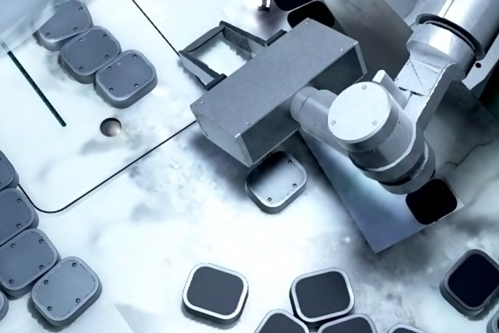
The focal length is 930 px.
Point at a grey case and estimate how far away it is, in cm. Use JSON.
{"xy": [76, 53], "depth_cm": 103.8}
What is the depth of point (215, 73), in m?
0.987
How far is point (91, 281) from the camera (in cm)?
92.4
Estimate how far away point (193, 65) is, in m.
1.017
